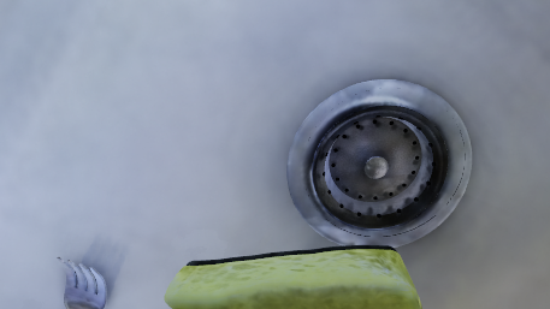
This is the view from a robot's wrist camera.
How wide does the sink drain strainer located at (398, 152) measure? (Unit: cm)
Around 8.3 cm across.
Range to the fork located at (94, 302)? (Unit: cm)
Looks like 24.2 cm.
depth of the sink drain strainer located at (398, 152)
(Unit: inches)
The sink drain strainer located at (398, 152) sits about 8.9 in away.
